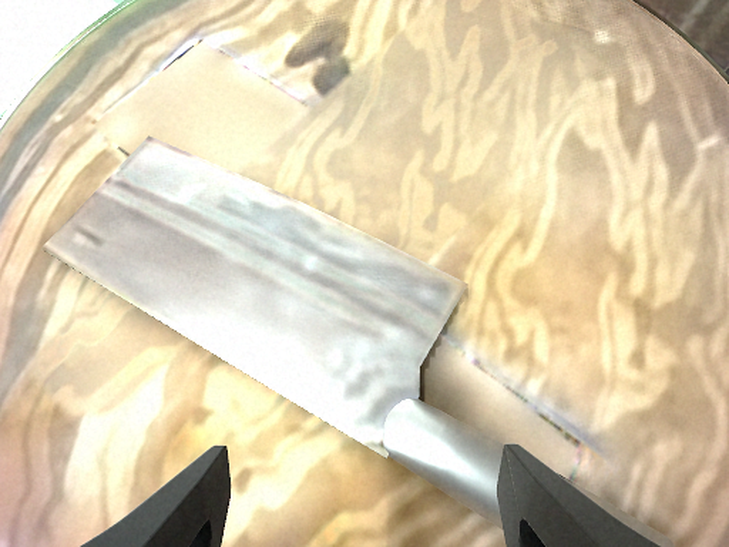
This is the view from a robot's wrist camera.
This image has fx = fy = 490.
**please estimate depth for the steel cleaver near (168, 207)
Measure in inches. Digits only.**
10.7

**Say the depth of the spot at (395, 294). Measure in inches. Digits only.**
9.9

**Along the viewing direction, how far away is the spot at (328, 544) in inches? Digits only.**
8.6

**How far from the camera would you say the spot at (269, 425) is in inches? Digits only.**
9.3

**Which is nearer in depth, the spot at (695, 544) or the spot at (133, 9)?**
spot at (695, 544)

